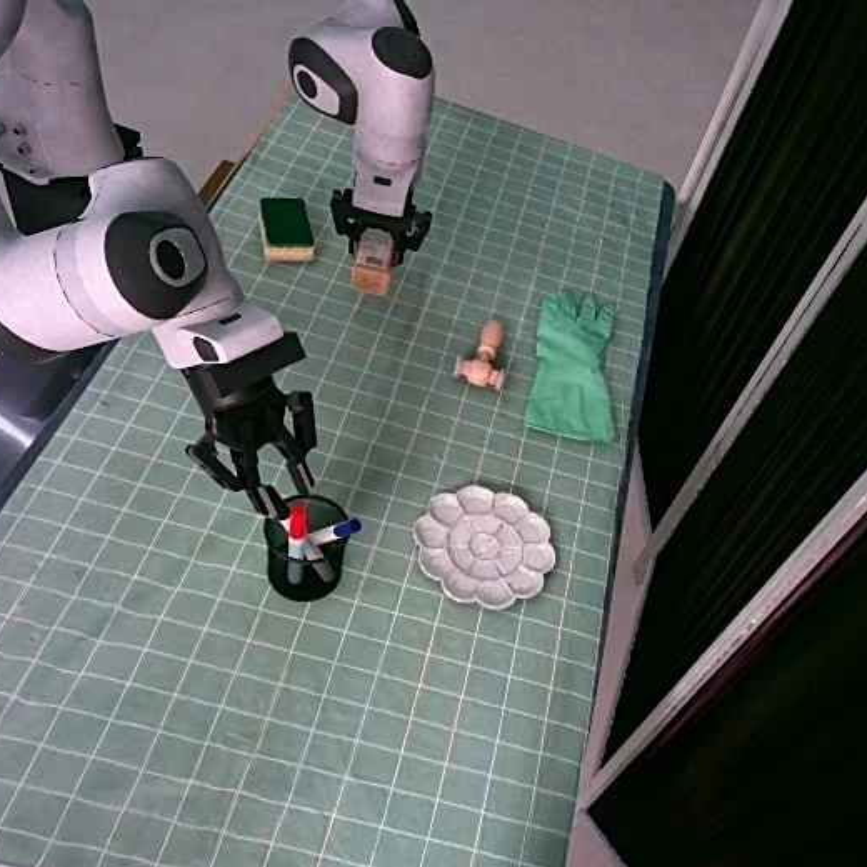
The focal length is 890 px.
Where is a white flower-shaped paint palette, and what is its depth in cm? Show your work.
Pixel: (481, 541)
Opposite edges: (413, 530), (553, 564)
Apparent size = sqrt((553 - 413)^2 + (564 - 530)^2) = 144 px
Actual size: about 17.9 cm
Depth = focal length * actual size / apparent size = 890 * 17.9 / 144 = 110.6 cm
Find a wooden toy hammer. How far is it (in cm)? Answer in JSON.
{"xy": [491, 342], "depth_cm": 129.8}
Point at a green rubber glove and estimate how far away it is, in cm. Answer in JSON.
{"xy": [556, 400], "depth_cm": 129.2}
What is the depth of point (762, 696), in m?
1.050
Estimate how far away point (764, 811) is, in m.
1.137
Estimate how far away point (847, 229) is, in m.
1.284
